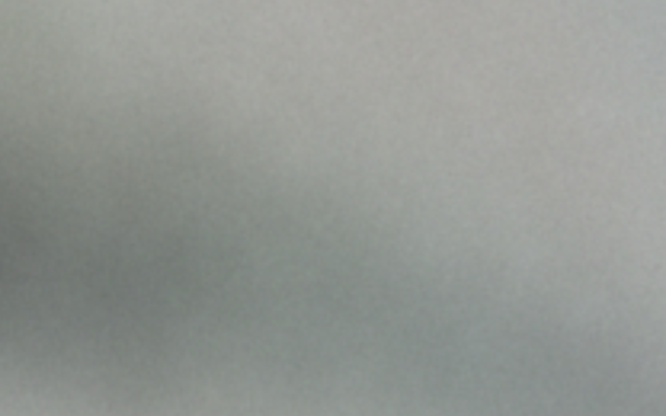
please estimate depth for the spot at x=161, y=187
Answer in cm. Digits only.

61

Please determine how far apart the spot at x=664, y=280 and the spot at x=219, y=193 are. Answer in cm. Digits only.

8

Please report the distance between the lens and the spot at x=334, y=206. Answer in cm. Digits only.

59

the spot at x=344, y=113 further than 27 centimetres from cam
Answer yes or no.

Yes

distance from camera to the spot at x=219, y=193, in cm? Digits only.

60

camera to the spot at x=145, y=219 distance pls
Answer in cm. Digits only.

61

